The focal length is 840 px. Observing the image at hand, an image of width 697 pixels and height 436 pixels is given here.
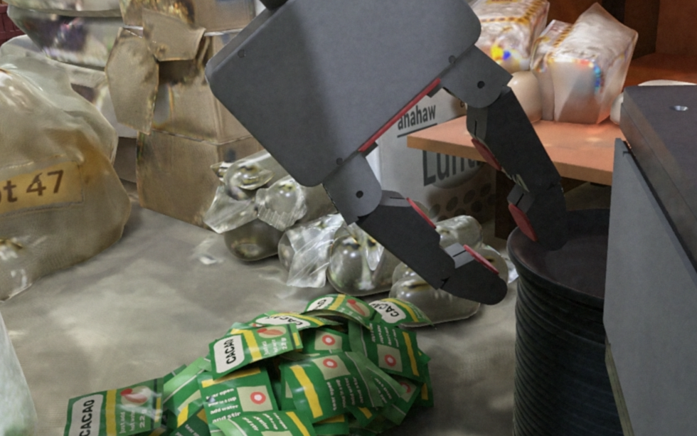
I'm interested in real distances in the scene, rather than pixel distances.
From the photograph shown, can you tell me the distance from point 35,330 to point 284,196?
0.380 m

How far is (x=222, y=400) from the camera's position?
75.4 cm

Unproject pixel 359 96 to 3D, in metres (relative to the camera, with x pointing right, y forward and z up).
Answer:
(0.008, 0.597, 0.087)

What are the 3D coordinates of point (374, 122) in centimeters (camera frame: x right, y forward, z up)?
(1.9, 60.7, 6.9)

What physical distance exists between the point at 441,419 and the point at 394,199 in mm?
333

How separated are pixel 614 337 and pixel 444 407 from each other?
42.9 cm

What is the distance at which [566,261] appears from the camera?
75.7 cm

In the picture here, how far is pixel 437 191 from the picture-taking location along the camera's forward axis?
51.32 inches

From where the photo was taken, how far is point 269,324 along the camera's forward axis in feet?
2.804

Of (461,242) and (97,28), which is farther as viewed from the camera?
(97,28)

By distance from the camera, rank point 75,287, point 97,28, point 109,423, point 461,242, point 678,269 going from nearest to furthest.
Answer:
point 678,269
point 109,423
point 461,242
point 75,287
point 97,28

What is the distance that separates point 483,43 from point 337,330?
1.561 feet

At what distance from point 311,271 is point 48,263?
43.9cm

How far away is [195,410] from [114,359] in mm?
313

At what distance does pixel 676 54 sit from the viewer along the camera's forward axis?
164.1cm

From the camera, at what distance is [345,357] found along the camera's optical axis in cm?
81.5

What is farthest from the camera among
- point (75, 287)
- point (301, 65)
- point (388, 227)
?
point (75, 287)

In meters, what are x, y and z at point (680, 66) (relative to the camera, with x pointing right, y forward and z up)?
(0.605, 1.529, 0.276)

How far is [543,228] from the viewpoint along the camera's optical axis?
675 millimetres

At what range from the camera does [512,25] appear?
1.144m

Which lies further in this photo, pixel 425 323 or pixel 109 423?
pixel 425 323

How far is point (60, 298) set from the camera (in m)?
1.213

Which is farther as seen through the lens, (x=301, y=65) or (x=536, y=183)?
(x=536, y=183)
